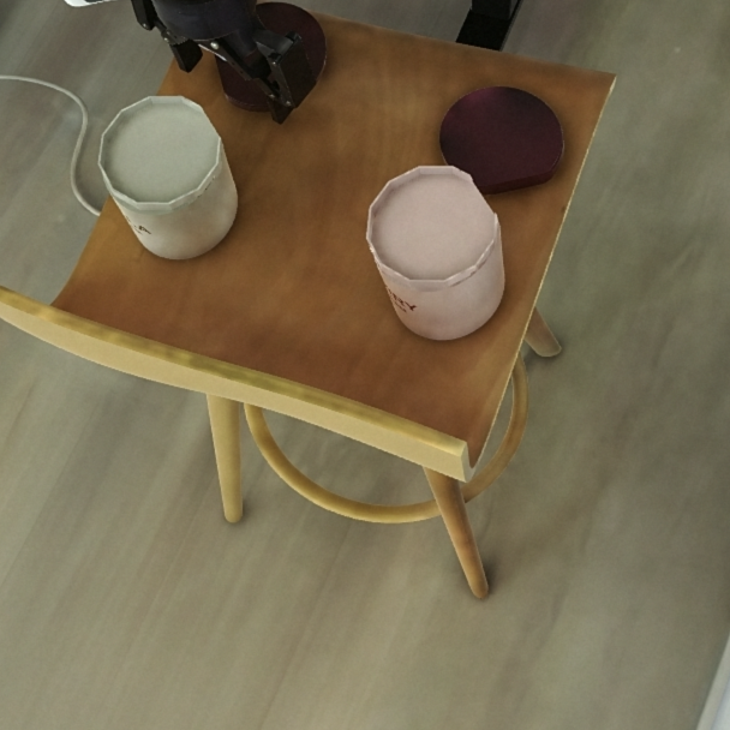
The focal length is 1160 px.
How long would a straight line from the ice cream tub at (149, 183) to point (76, 133) be? I need it in inches. No need to be exact.
Around 35 in.
What's the spatial distance between point (54, 698) and point (444, 506)? I need it in inches. No need to be exact.
The distance is about 22 in.
Compare the depth of the ice cream tub at (149, 183) and point (54, 698); which is closer to the camera?
The ice cream tub at (149, 183), by the look of it.
Point (586, 388): more than 86 in from the lens or not? Return a boolean.
False
Tell me if point (265, 347) is beyond 17 in from the camera. Return a boolean.
True
How far is it from point (204, 165) over to point (586, 388)? I need it in inches. No need to be exact.
30 in
Between point (300, 119) and point (444, 506), which is at greater depth?
Point (444, 506) is farther.
